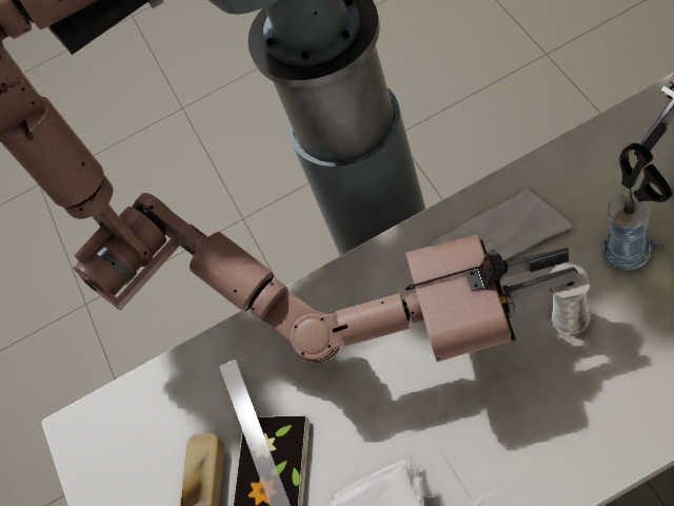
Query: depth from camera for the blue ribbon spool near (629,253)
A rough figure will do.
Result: About 1.3 metres.
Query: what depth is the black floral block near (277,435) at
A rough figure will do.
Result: That's 1.3 metres.
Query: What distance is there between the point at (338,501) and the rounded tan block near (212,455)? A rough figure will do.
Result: Somewhere around 0.2 metres.
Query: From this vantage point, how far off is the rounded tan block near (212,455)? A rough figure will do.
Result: Depth: 1.3 metres.
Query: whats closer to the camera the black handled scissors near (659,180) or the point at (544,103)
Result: The black handled scissors near (659,180), I think.
